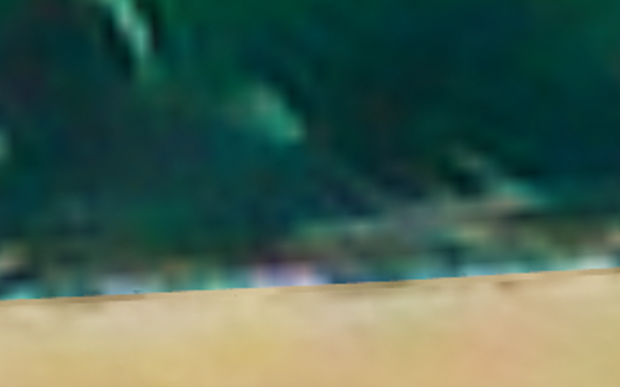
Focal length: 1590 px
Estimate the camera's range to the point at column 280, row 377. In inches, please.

8 inches

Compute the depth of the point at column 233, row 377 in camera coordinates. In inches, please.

8 inches

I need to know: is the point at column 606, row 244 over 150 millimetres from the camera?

yes

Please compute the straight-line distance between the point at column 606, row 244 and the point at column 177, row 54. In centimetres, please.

7 centimetres

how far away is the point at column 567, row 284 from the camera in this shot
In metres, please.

0.22 metres

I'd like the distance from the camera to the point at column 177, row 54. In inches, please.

9 inches

